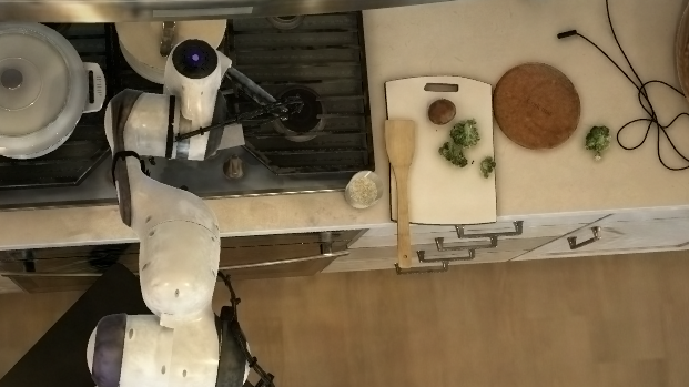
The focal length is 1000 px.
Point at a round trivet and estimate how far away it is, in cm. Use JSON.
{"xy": [551, 112], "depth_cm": 204.4}
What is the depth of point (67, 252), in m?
2.04
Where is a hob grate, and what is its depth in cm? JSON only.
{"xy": [300, 170], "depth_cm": 192.4}
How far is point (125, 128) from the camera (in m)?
1.50
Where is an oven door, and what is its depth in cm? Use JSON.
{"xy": [246, 256], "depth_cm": 229.3}
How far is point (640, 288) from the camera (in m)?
3.00
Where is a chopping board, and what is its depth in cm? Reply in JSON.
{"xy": [429, 174], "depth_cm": 199.0}
